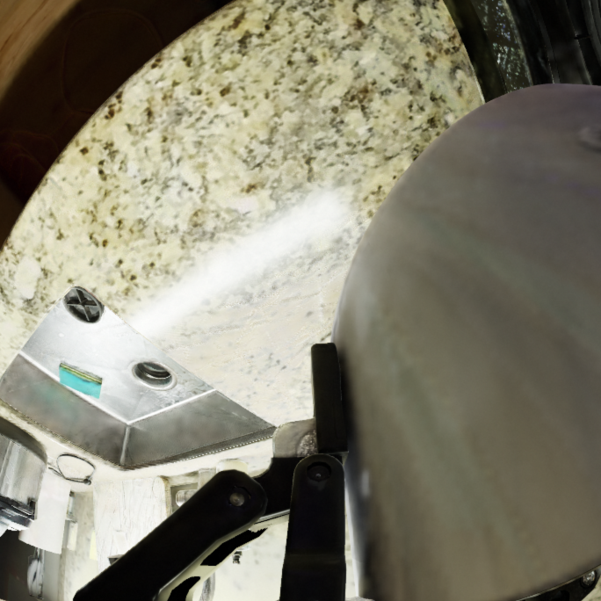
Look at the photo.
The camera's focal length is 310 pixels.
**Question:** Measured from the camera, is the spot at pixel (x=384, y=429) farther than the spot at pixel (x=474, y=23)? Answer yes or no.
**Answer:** no

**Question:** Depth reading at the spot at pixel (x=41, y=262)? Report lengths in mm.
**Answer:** about 224 mm

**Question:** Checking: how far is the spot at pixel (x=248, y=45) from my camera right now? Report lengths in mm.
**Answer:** about 144 mm

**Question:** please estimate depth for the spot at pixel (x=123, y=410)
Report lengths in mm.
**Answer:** about 686 mm

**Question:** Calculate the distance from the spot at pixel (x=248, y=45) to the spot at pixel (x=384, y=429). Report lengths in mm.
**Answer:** about 212 mm

